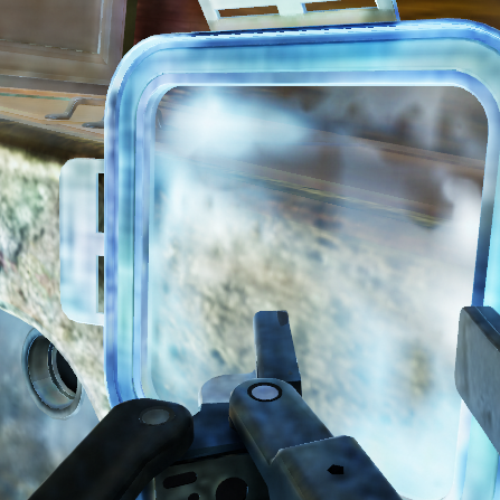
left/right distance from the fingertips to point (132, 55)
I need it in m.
0.069 metres to the left, approximately.
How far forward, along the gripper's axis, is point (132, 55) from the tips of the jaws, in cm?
13.7 centimetres forward.
